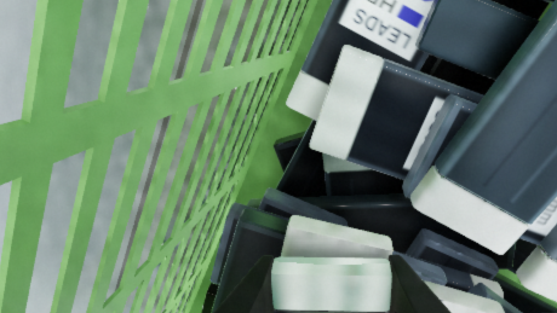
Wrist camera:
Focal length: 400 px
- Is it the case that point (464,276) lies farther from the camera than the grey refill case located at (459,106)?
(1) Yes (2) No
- (1) Yes
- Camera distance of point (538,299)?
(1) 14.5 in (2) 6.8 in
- (2) 6.8 in
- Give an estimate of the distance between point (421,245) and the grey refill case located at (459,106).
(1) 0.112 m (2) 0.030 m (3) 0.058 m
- (3) 0.058 m
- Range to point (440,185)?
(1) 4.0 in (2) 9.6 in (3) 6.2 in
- (1) 4.0 in
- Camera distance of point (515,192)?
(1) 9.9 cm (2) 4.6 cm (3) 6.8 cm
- (1) 9.9 cm
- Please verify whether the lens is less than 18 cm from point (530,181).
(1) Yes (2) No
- (1) Yes
